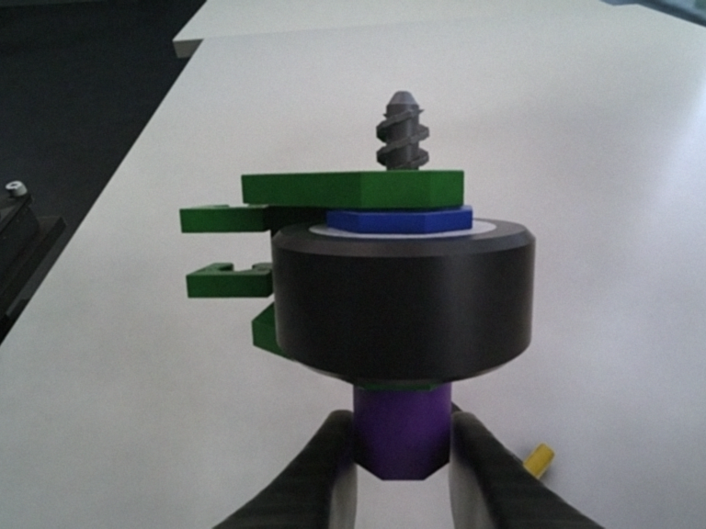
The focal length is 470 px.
Input: Pick the nearer of the wheel located at (335, 286) and the green angular bracket located at (264, 211).
Output: the wheel
Input: Pick the nearer of pixel (507, 433) and pixel (302, 69).
Output: pixel (507, 433)
Input: Pick the nearer of pixel (630, 79) and pixel (452, 173).
Output: pixel (452, 173)
Input: Pick the nearer of pixel (284, 153) and pixel (364, 270).
Output: pixel (364, 270)
Input: the camera and pixel (356, 311) more than 6 cm apart? (yes/no)
Output: yes
Input: Measure how far the green angular bracket located at (264, 211) and the wheel located at (335, 286) are from each other.
Output: 6.2 cm
